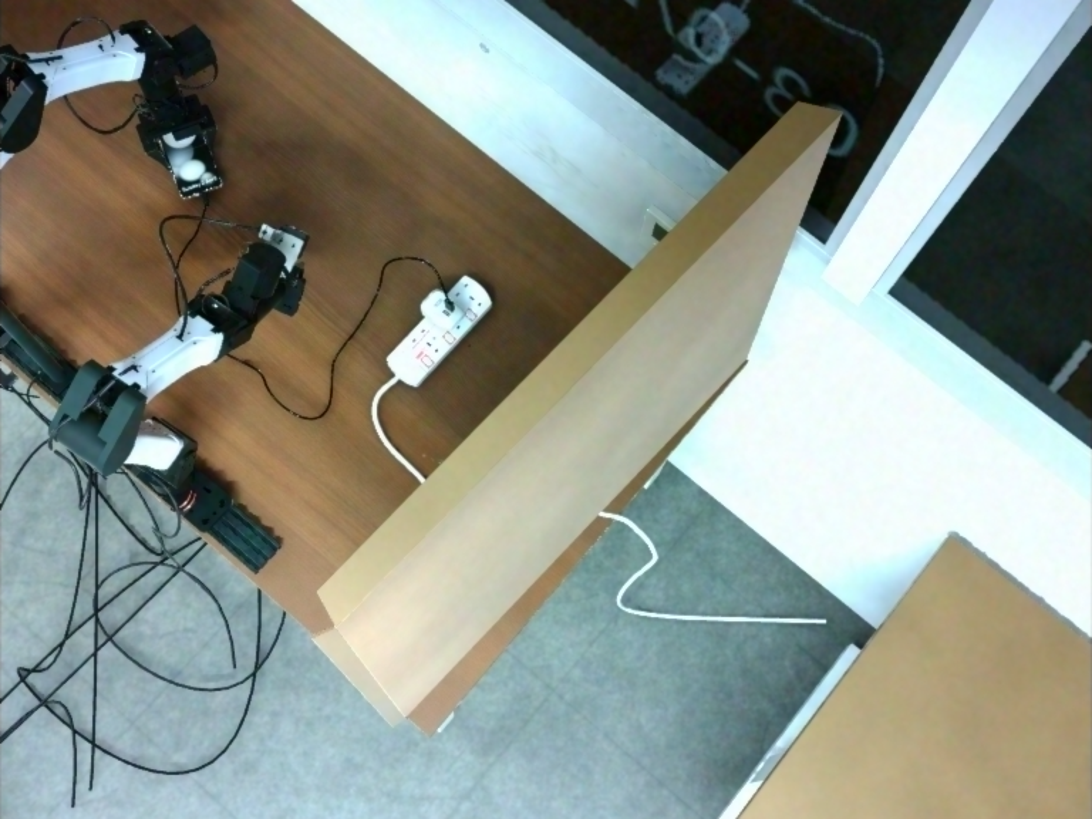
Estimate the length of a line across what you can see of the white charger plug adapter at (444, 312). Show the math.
Physical size ≈ 6.7 cm
Edge pixels: (426, 298), (458, 323)
Size in the image = √((458 − 426)² + (323 − 298)²) = 41 px
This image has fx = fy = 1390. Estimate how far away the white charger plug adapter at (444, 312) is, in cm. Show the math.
Distance = focal length × physical size / size in the image = 1390 × 6.7 / 41 = 227.1 cm
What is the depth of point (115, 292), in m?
2.309
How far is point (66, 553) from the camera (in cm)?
291.4
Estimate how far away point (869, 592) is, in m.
2.810
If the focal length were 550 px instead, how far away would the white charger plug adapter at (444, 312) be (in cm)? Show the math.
Distance = focal length × physical size / size in the image = 550 × 6.7 / 41 = 89.9 cm
